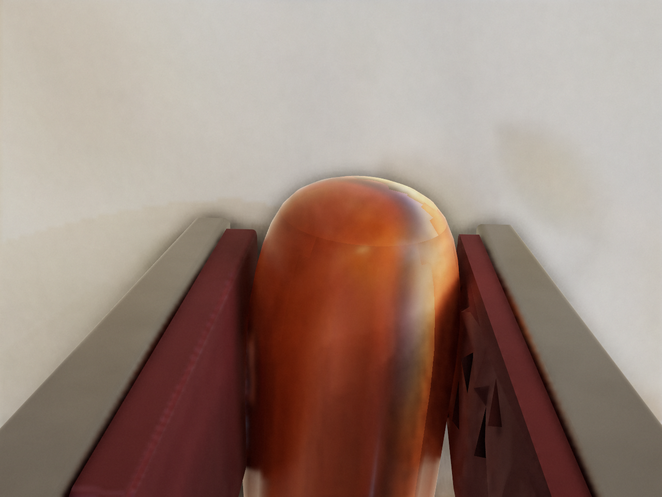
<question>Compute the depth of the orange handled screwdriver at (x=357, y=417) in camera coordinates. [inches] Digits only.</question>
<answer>2.4</answer>
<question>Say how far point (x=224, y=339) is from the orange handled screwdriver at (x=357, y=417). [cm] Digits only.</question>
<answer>1.3</answer>
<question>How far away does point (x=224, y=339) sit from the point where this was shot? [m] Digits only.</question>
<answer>0.059</answer>
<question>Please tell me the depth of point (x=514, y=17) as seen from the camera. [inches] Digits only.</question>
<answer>2.8</answer>
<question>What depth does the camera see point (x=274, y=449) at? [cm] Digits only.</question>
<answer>6.5</answer>
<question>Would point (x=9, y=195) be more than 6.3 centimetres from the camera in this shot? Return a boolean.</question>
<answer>true</answer>
